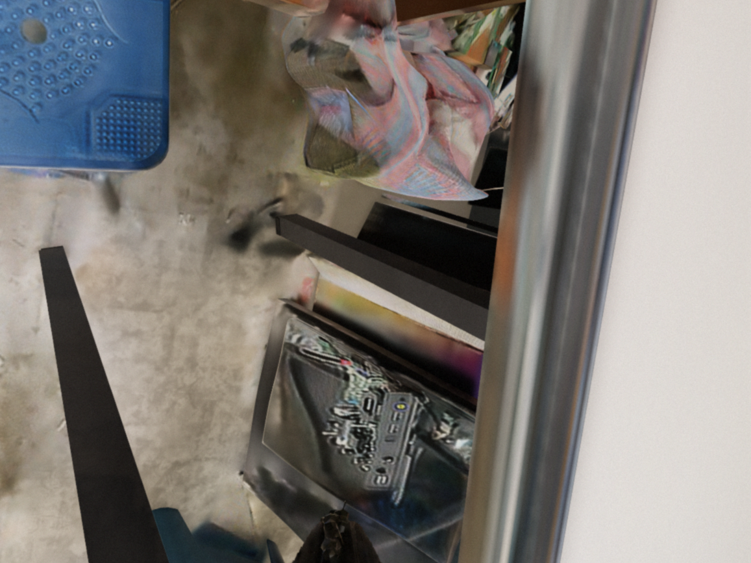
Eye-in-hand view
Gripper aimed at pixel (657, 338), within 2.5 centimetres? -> No
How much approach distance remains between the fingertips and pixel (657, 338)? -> About 1.7 centimetres
